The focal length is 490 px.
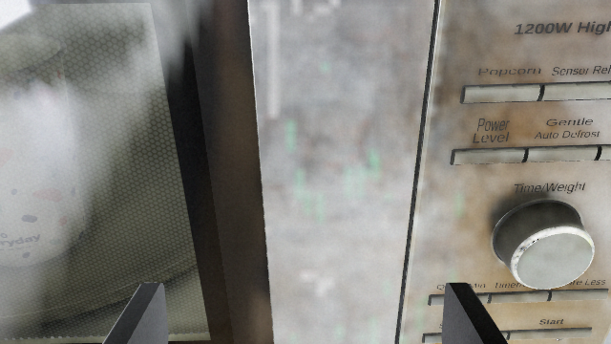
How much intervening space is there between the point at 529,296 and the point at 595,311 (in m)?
0.031

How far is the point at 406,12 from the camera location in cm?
12.9

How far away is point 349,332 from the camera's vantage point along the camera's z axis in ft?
0.640

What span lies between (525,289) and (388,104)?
0.315ft

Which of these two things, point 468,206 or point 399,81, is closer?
point 399,81

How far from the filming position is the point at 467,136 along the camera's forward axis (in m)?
0.150

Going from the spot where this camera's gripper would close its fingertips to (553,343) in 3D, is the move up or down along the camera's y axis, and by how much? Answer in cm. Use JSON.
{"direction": "down", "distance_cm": 3.3}

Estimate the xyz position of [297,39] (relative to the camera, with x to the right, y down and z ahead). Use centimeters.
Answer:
(-0.2, -3.5, 13.2)

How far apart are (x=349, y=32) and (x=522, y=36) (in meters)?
0.047

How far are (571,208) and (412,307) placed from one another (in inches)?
2.61

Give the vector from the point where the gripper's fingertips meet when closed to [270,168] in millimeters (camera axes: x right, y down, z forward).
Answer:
(-11, -39, 1)

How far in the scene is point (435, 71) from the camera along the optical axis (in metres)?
0.138

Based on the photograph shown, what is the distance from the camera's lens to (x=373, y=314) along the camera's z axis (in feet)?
0.624

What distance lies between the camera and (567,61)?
0.138m

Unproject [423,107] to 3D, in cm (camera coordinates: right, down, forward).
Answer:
(3.5, -1.9, 14.8)

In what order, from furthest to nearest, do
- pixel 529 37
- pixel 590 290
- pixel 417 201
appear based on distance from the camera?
pixel 590 290
pixel 417 201
pixel 529 37

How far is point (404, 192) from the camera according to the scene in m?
0.160

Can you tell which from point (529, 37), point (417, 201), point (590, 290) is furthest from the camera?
point (590, 290)

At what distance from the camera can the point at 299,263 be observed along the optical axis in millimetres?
175

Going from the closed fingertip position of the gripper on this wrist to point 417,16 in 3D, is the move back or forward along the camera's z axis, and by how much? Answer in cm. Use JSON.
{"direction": "back", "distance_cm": 2.3}

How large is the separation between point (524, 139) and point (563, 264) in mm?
44

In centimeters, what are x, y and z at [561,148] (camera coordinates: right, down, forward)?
(7.9, -0.7, 15.2)

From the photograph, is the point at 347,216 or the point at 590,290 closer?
the point at 347,216

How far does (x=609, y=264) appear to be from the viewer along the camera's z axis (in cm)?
18.0

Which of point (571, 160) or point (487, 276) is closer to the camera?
point (571, 160)

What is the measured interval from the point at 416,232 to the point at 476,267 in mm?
29

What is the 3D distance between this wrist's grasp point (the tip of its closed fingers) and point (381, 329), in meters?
0.057
